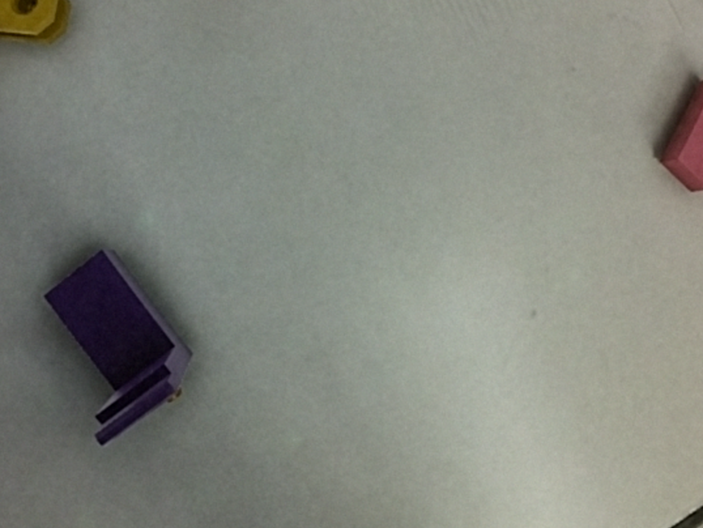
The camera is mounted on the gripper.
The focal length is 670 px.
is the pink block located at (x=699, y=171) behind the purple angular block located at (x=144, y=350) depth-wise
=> Yes.
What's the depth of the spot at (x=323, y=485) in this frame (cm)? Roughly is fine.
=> 23
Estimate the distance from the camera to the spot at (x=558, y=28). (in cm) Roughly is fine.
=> 24
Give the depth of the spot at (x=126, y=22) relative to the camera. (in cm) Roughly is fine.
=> 21
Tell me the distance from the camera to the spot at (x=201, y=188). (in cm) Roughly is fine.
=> 22
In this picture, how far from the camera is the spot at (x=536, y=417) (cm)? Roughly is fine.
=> 24
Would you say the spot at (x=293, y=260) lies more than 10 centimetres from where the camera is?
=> Yes.
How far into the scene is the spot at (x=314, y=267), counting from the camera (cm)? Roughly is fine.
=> 23
